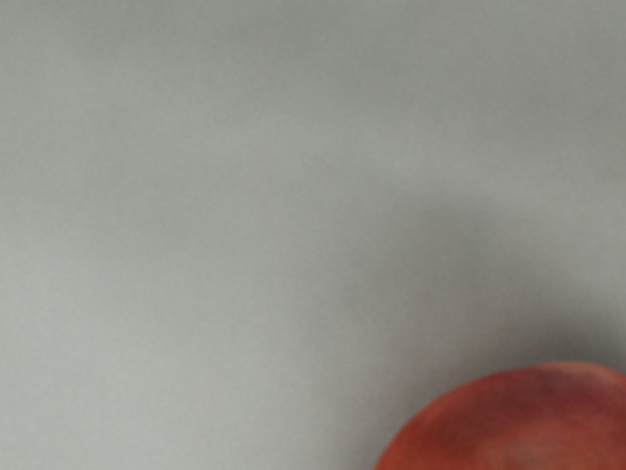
- distance from camera to point (380, 10)? Use cm. Return JSON.
- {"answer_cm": 21.4}
- Distance of point (593, 98) from the lens? Use cm. Return JSON.
- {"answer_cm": 21.7}
- What is the Euclidean distance between point (195, 5) and point (380, 10)? Use cm. Return JSON.
- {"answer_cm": 2.6}
- Range to point (195, 5)? Use cm. Return JSON.
- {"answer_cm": 21.3}
- Please estimate how far point (593, 98) lies from point (179, 457). Use cm. Return JSON.
- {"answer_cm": 7.9}
- From the camera, how far is point (150, 120)? Use cm. Return JSON.
- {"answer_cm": 21.5}
- Estimate the camera's range to point (168, 410). Use cm. Return JSON.
- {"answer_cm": 22.1}
